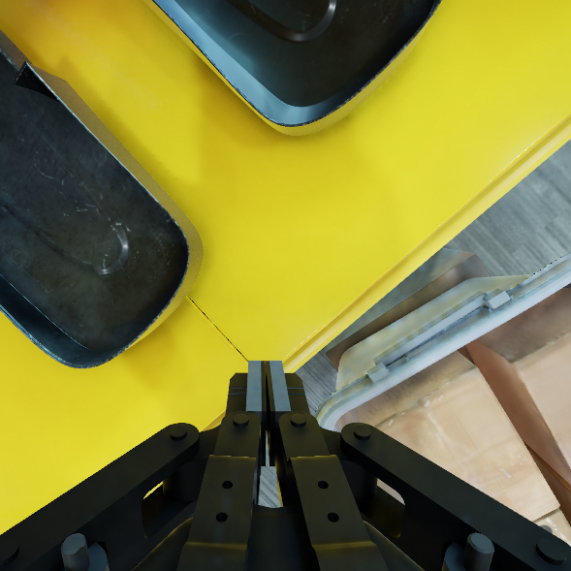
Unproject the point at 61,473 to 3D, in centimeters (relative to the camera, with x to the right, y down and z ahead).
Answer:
(-19.0, 16.0, 33.5)

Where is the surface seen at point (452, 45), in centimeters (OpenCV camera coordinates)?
(10.6, -15.3, 28.0)

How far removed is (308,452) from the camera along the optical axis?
0.114 meters

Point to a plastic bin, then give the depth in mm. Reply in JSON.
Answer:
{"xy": [369, 363], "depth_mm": 707}

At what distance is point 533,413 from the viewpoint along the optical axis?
22.19 inches

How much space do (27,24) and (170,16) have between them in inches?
5.10

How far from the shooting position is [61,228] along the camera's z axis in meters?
0.300

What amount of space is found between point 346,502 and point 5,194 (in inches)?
12.77

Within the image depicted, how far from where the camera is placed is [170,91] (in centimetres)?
29.0

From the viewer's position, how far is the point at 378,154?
29.1 cm

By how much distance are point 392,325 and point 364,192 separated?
2.004ft

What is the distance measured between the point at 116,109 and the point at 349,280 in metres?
0.207

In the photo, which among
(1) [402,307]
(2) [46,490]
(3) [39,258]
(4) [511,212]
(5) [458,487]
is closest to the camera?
(5) [458,487]

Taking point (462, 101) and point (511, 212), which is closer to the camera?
point (462, 101)

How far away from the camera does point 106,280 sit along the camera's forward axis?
307mm

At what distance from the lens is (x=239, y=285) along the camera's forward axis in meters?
0.307

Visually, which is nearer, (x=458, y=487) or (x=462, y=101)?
(x=458, y=487)

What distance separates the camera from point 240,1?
27.4 cm
